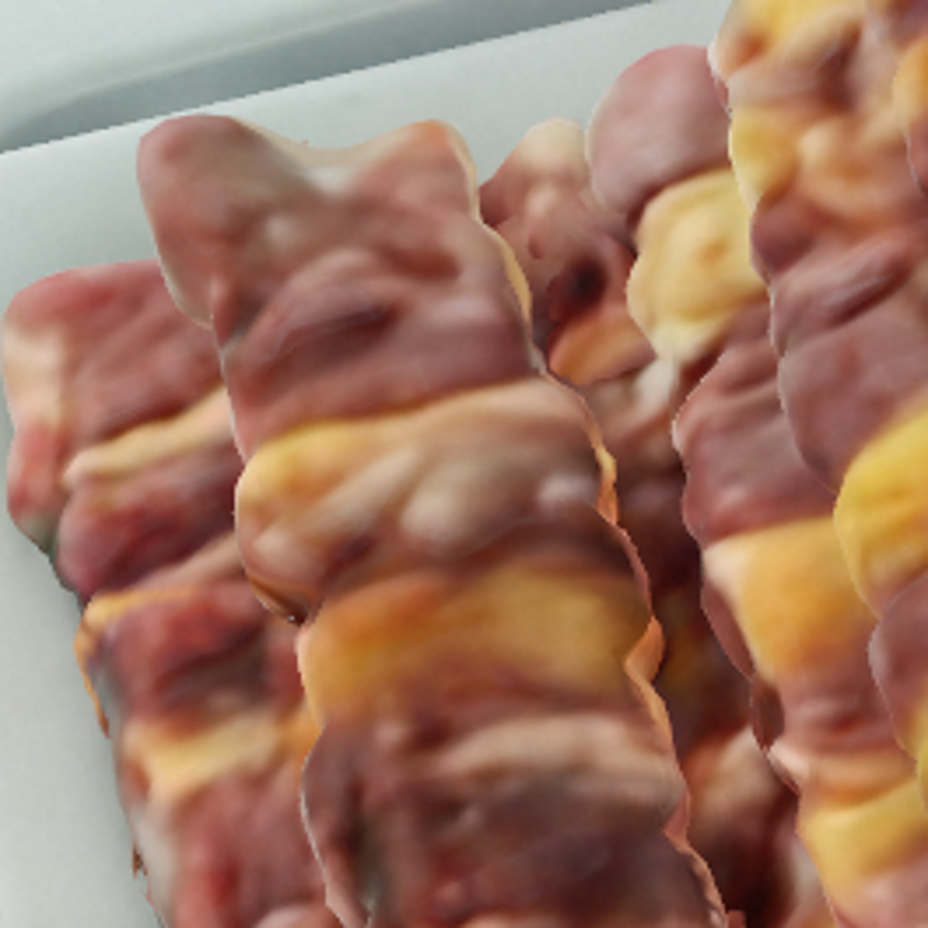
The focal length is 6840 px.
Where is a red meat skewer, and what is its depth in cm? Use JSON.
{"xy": [439, 663], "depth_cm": 93.7}
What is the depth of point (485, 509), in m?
0.957
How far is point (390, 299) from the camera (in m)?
0.981
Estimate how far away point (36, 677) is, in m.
0.985
